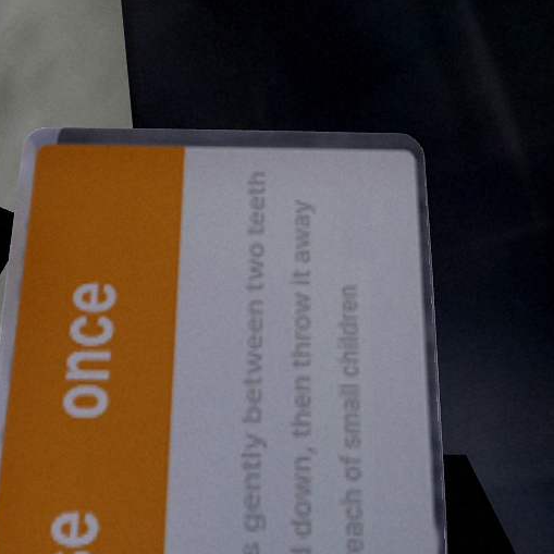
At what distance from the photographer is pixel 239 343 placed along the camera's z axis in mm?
77

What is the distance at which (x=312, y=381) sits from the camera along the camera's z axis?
0.075 metres

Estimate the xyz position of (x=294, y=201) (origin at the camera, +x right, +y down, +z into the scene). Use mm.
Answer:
(2, -10, 81)

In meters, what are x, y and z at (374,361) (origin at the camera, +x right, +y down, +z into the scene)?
(0.012, 0.011, 0.076)

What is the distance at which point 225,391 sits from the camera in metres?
0.075

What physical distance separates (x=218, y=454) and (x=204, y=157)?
3.9cm

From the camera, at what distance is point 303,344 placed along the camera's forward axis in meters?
0.076

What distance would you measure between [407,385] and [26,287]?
0.051 metres

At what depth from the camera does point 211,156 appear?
8.3 cm

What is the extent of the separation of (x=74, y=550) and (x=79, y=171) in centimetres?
4.8

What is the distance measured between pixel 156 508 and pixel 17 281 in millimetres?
34

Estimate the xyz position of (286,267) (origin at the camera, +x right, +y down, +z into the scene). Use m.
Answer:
(0.001, -0.001, 0.079)

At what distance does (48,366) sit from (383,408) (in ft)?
0.140

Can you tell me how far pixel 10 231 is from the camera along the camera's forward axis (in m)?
0.145

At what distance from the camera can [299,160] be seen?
0.270ft

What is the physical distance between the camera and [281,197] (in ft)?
0.266

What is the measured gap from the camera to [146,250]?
0.080 m
